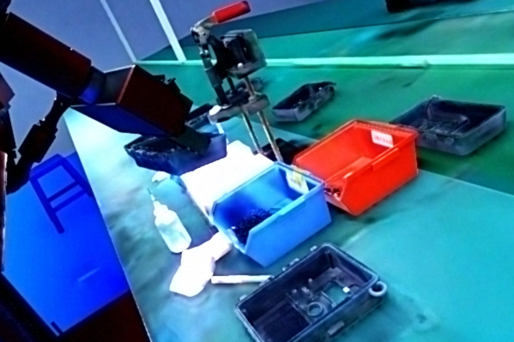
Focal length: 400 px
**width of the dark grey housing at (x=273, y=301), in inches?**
Approx. 5.4 in.

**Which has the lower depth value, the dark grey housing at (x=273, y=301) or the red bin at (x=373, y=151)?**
The dark grey housing.

